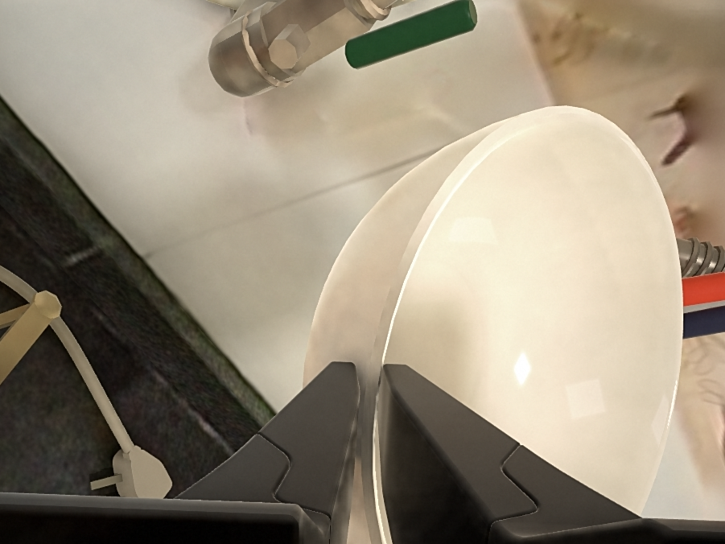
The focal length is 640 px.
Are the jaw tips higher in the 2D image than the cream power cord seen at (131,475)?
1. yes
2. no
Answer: 1.
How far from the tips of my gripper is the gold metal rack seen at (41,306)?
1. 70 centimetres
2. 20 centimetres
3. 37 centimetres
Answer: 2.
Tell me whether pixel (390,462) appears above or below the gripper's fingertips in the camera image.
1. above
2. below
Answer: 2.
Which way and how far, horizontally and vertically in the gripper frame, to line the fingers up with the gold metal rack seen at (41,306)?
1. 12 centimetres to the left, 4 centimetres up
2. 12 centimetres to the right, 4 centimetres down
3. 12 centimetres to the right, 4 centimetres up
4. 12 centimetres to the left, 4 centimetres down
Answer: 4.
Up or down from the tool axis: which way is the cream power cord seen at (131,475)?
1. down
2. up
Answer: 1.
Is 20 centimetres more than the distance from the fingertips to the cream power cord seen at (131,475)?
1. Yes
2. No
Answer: 2.
